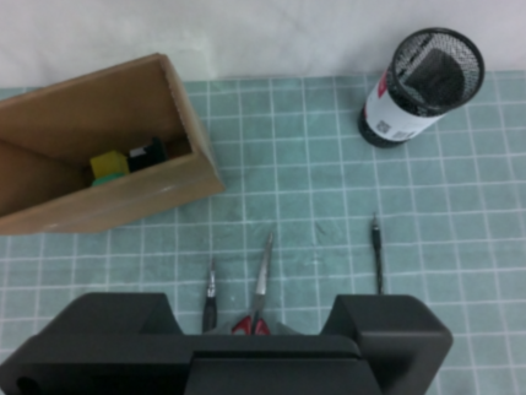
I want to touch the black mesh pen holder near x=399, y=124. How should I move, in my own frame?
Head 0.166 m to the right, 0.128 m up and 0.161 m forward.
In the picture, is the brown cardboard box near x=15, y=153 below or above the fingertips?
In the picture, the brown cardboard box near x=15, y=153 is above the fingertips.
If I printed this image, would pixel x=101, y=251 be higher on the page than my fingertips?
Yes.
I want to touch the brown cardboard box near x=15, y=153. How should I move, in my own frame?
Head 0.245 m to the left, 0.100 m up and 0.126 m forward.
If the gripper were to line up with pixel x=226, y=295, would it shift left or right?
Looks like left.
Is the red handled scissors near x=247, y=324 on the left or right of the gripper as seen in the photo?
I'd say left.
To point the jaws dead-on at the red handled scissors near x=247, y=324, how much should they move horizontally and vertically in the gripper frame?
The alignment correction needed for the red handled scissors near x=247, y=324 in the gripper's own frame is 0.011 m to the left and 0.103 m down.
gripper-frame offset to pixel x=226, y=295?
Using the gripper's own axes, the move from the fingertips to pixel x=226, y=295 is 0.039 m to the left, 0.079 m down and 0.115 m forward.
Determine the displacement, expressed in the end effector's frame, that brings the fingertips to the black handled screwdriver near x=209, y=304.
The hand-frame displacement from the fingertips to the black handled screwdriver near x=209, y=304 is 0.058 m to the left, 0.078 m down and 0.097 m forward.
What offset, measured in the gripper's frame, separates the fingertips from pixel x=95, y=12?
Pixel x=95, y=12 is 0.166 m to the left, 0.235 m up and 0.190 m forward.
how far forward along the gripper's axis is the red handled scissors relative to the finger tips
Roughly 0.089 m.
